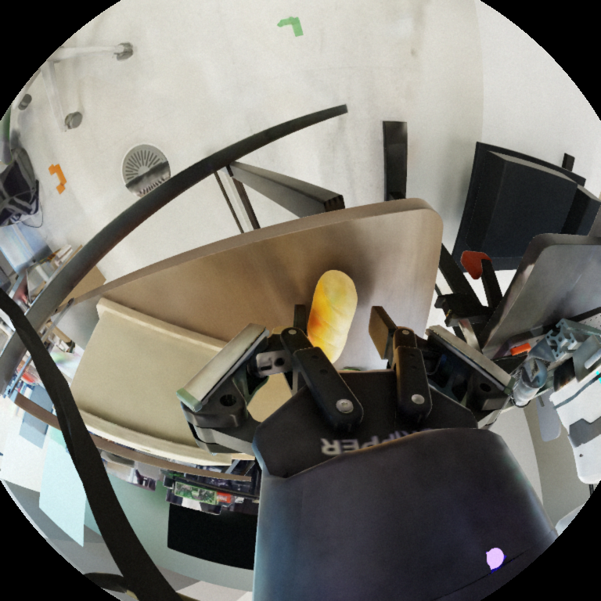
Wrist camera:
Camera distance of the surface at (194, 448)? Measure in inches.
5.6 inches
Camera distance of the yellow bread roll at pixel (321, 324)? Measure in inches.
6.3 inches
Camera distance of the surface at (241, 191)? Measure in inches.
17.0 inches
